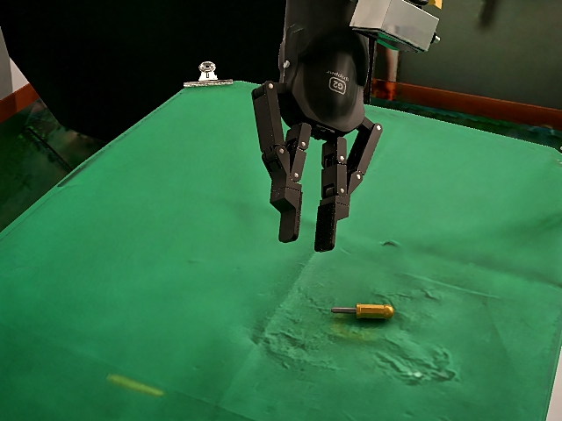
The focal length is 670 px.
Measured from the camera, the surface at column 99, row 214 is 79 cm away.
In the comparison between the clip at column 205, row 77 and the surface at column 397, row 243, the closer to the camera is the surface at column 397, row 243.
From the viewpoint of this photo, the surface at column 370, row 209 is 78 cm away.
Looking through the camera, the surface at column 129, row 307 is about 66 cm away.
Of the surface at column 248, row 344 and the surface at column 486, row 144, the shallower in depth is the surface at column 248, row 344.
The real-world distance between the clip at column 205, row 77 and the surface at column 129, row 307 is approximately 50 cm.
